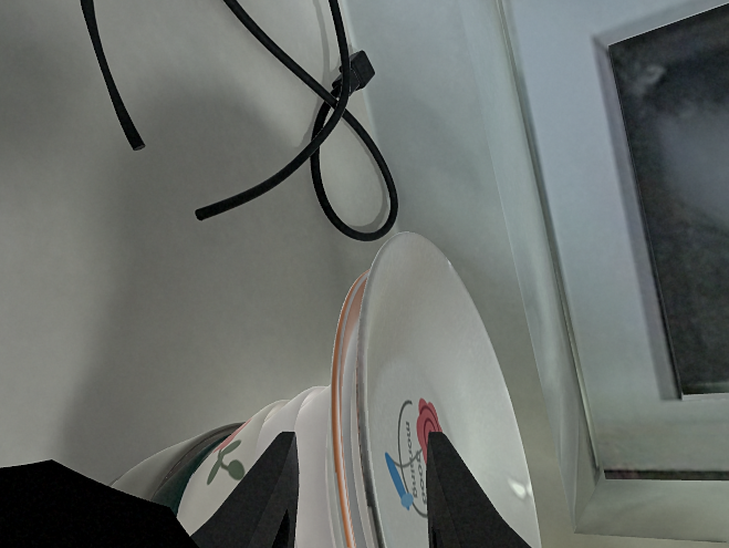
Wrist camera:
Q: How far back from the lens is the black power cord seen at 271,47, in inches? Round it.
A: I'd estimate 17 in.
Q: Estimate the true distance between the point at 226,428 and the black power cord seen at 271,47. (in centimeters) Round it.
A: The distance is about 28 cm.
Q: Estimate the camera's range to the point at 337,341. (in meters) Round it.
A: That's 0.19 m.
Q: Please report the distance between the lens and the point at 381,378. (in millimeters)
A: It's 246 mm away.
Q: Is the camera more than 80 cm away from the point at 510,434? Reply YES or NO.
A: NO
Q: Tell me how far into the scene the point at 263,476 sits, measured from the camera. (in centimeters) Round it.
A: 10 cm from the camera.
